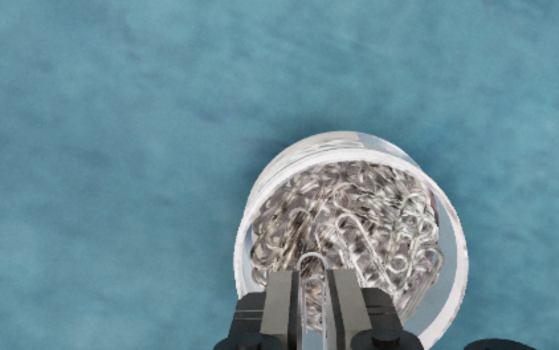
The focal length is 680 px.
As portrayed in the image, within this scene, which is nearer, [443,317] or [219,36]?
[443,317]

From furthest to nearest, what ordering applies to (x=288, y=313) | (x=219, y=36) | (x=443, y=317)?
1. (x=219, y=36)
2. (x=443, y=317)
3. (x=288, y=313)

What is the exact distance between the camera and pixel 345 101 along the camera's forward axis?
197mm

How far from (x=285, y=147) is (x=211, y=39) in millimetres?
37

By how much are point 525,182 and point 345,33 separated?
70 mm

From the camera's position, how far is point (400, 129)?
0.198 meters

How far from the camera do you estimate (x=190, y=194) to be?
204 millimetres

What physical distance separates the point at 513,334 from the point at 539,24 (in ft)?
0.313

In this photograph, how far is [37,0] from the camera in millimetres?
194

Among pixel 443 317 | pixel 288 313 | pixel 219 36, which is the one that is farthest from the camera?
pixel 219 36

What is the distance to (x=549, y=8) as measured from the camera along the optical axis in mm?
190

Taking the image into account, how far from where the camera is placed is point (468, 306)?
209 millimetres

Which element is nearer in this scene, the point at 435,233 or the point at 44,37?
the point at 435,233

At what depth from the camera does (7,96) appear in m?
0.199

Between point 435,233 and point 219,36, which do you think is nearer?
point 435,233

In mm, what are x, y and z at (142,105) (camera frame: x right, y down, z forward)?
(-39, -20, 199)

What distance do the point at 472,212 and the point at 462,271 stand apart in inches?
1.61

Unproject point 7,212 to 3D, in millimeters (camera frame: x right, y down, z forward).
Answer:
(-81, 11, 206)

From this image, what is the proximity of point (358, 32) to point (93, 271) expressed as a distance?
107mm

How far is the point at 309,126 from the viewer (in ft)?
0.652

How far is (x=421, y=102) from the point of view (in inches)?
7.73

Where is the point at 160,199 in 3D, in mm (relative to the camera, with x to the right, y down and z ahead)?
(-35, 7, 204)

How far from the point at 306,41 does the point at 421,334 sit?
3.43 inches
